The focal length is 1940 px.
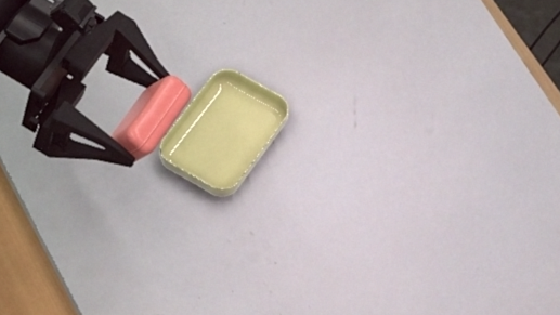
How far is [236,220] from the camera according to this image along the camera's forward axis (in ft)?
5.88

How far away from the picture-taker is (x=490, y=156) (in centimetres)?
184.6

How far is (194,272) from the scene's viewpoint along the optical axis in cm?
176.4

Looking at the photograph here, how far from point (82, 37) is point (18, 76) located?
0.06 meters

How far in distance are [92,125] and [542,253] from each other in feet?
1.49

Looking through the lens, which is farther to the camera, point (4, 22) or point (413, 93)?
point (413, 93)

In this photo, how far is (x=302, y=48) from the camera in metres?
1.89

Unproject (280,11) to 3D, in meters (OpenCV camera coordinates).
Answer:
(0.000, -0.145, 1.915)

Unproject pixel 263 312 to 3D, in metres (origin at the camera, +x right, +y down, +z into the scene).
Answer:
(-0.015, 0.140, 1.748)

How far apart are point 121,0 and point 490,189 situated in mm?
408

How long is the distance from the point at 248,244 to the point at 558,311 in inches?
11.45

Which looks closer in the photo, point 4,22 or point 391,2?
point 4,22

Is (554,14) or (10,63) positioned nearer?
(10,63)

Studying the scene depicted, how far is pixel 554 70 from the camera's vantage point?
2.68 m

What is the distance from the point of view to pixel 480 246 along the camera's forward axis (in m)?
1.80

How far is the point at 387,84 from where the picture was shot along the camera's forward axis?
1.88 meters

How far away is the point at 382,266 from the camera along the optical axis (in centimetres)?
177.9
